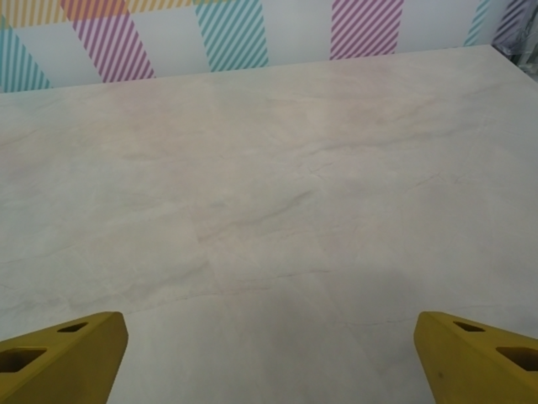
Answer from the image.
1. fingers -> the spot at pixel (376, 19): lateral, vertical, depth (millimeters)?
Right by 137 millimetres; up by 140 millimetres; forward by 359 millimetres.
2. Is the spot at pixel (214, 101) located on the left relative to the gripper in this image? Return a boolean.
True
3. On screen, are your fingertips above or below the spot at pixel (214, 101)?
Below.
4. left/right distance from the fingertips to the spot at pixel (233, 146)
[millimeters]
Left by 36 millimetres.
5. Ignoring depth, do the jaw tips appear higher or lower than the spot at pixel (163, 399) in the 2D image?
Higher.
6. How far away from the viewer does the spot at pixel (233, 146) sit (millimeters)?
278 millimetres.
